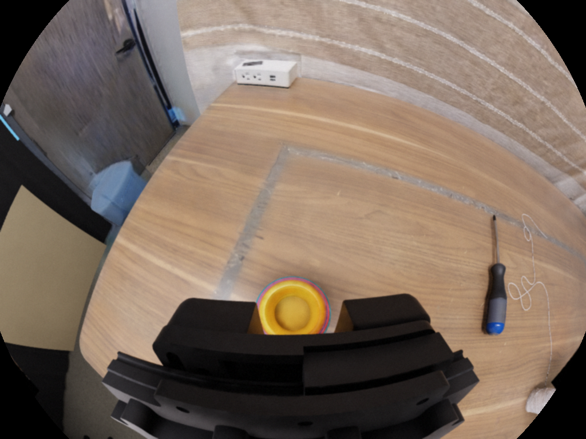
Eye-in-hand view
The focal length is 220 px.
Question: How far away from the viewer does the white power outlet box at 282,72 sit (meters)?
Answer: 0.402 meters

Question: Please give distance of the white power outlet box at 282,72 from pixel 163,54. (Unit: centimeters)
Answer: 149.0 centimeters

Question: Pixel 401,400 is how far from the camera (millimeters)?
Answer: 21 millimeters

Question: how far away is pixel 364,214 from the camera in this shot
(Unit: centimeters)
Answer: 28.9 centimeters

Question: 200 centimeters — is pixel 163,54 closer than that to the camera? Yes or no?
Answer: yes

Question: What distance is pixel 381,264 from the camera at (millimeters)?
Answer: 256 millimeters

